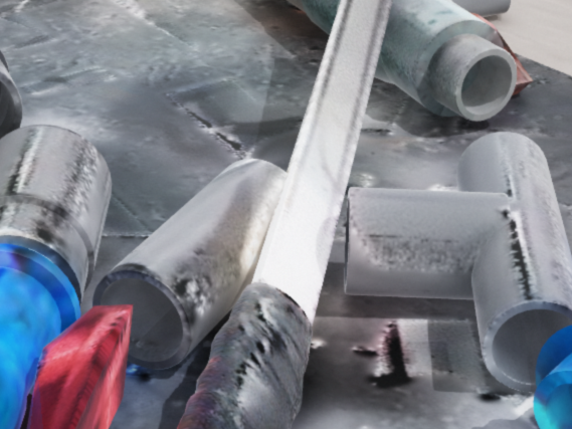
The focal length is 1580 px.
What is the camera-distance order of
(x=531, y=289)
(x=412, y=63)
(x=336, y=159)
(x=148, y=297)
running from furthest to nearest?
(x=412, y=63) → (x=336, y=159) → (x=148, y=297) → (x=531, y=289)

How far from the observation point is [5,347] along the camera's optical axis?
0.314 meters

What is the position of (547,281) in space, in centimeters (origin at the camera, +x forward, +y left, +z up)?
(34.4, -5.7, -1.5)

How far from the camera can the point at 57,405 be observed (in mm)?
298

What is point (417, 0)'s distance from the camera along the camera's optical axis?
0.479 metres

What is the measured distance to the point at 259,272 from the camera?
14.12 inches

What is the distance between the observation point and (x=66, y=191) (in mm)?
364

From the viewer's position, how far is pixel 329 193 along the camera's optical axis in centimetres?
39.5

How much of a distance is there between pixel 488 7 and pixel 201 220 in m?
0.884

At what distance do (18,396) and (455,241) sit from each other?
0.369ft

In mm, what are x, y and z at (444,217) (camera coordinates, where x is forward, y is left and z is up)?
(369, -37, -1)

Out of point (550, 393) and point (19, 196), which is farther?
point (19, 196)

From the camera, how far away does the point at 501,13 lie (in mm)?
1232

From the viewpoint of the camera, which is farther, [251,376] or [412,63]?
[412,63]

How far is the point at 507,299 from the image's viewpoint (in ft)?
1.120

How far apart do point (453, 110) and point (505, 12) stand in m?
0.790

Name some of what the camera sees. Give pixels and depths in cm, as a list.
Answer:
- grey tee (472, 245): 36.7 cm

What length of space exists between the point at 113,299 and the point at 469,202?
8.7cm
